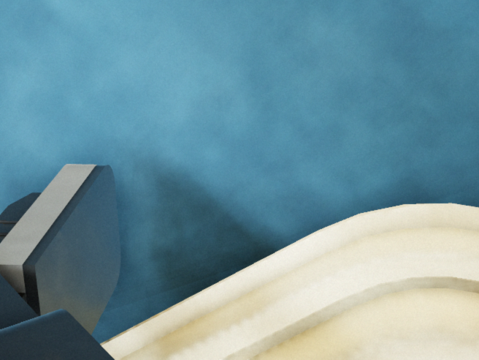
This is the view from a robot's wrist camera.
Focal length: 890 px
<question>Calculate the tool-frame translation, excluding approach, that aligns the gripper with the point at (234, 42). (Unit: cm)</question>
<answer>To line the gripper up with the point at (234, 42) in its own frame, it should move 2.4 cm to the left and 2.6 cm up.</answer>
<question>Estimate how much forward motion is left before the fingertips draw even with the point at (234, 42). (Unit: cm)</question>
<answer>1.3 cm forward.</answer>
